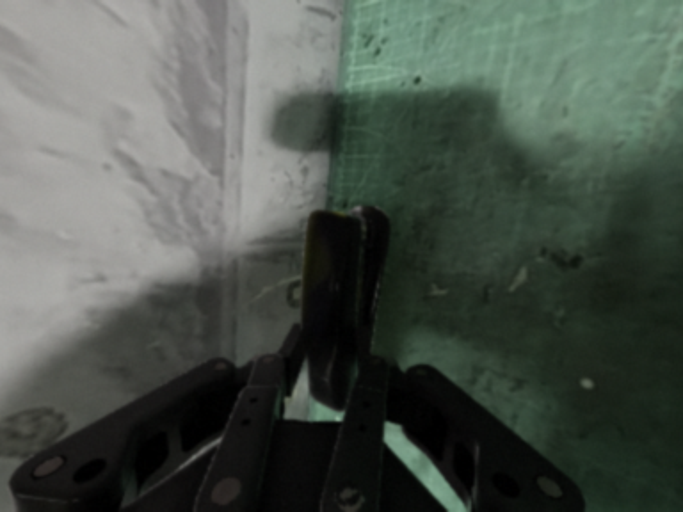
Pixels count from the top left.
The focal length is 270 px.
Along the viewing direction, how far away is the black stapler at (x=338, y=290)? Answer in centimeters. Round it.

13 cm

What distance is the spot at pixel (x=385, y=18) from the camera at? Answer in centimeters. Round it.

18 cm

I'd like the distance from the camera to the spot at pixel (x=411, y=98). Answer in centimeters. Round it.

17 cm

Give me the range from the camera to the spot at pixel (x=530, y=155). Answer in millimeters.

137 mm

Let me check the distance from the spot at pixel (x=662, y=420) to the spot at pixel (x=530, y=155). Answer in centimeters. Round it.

14 cm

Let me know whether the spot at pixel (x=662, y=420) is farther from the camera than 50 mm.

yes

